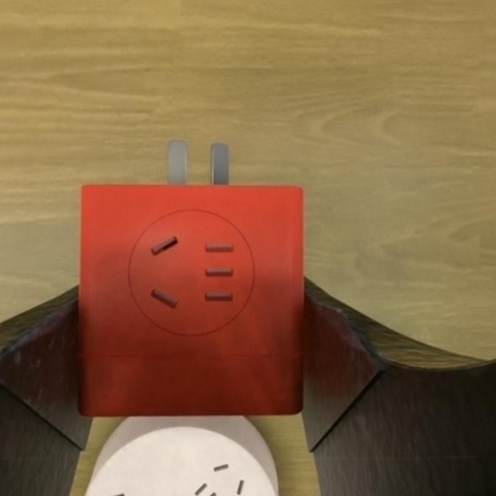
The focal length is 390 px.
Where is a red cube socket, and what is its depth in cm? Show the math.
Position in the image: (221, 323)
Opposite edges: (190, 185), (190, 416)
Size in the image = 416 - 185 = 231 px
Physical size ~ 6.0 cm
Depth = focal length * physical size / size in the image = 390 * 6.0 / 231 = 10.1 cm
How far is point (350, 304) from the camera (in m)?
0.225
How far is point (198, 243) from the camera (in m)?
0.102
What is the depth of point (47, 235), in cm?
21.9
